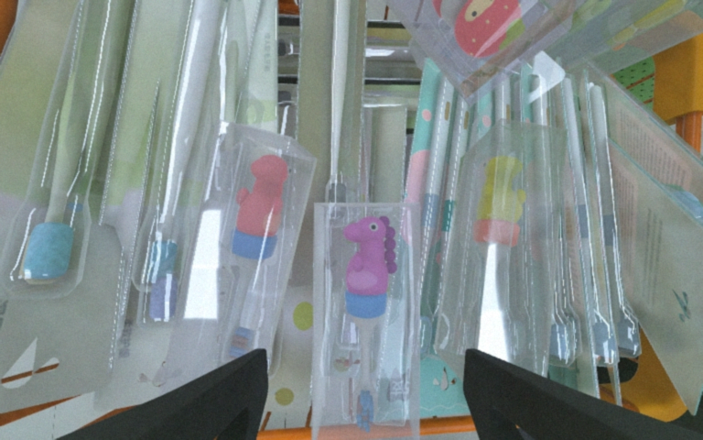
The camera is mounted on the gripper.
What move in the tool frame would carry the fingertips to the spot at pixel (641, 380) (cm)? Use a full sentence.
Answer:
The fingertips will meet the spot at pixel (641, 380) after a gripper-frame move of 23.6 cm right, 11.1 cm down and 12.8 cm forward.
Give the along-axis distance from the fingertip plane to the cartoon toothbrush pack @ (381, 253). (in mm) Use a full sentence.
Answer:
The remaining forward travel before the fingers are even with the cartoon toothbrush pack @ (381, 253) is 50 mm.
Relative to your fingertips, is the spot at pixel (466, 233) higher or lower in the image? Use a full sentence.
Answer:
The spot at pixel (466, 233) is higher in the image.
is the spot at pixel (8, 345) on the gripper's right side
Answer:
no
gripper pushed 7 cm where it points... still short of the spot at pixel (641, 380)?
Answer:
yes
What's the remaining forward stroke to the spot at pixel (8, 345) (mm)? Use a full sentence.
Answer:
Along the gripper's pointing direction, the spot at pixel (8, 345) lies ahead of the fingertips by 17 mm.
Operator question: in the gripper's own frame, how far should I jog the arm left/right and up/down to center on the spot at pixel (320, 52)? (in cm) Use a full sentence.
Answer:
The alignment correction needed for the spot at pixel (320, 52) in the gripper frame is 2.4 cm left and 13.6 cm up.
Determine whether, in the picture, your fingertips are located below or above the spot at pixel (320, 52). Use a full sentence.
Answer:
The fingertips appear below the spot at pixel (320, 52) in the picture.
